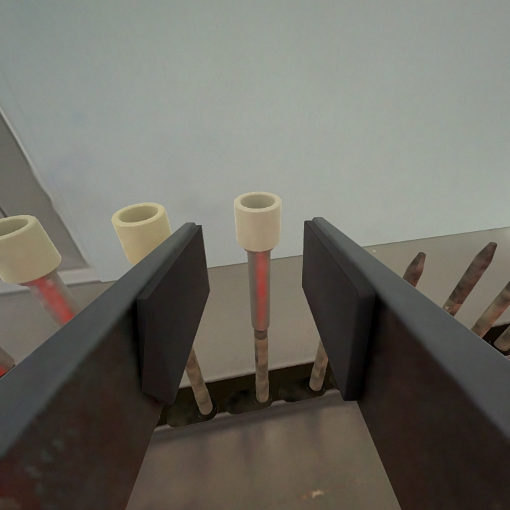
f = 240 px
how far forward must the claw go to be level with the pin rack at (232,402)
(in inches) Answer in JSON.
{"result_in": 2.5}
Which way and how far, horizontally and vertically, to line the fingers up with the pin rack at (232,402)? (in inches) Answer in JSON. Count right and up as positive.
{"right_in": -0.8, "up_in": -6.7}
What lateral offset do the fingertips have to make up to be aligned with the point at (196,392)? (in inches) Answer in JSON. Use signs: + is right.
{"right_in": -1.8}
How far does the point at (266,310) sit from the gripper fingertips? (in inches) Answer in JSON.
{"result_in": 2.4}
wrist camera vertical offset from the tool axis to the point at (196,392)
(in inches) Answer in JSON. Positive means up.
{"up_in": -5.3}
